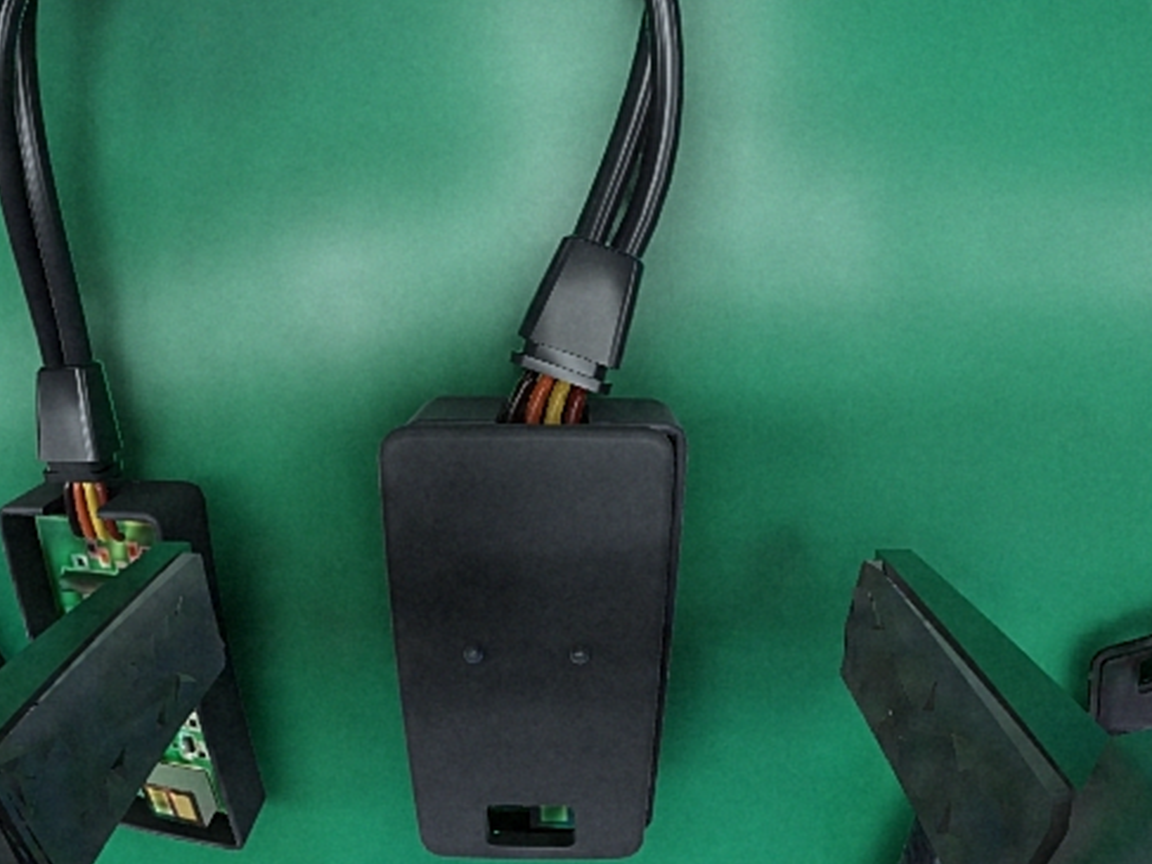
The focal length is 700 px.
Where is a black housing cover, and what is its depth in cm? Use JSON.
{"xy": [490, 510], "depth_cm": 8.2}
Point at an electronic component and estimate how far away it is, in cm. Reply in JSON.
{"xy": [83, 413], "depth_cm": 8.2}
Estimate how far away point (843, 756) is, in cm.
12.2
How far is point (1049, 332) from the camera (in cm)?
9.2
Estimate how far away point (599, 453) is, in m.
0.080
